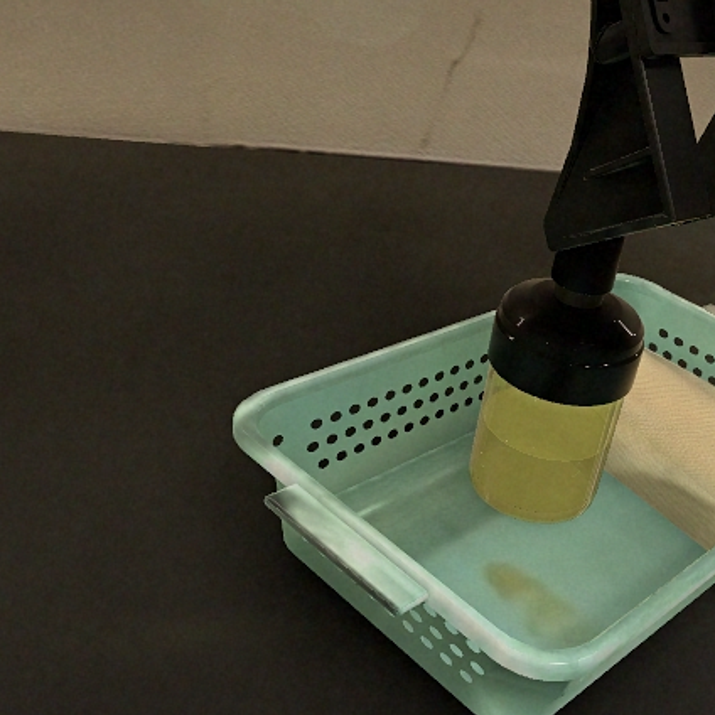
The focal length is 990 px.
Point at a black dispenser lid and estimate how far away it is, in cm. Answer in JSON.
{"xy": [601, 338], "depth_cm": 40.2}
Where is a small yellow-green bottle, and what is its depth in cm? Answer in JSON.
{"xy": [510, 466], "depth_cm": 43.4}
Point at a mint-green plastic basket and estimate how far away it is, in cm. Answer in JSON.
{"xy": [424, 560], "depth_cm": 41.7}
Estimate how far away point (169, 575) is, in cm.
38.8
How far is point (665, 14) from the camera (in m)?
0.31
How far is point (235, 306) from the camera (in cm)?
57.4
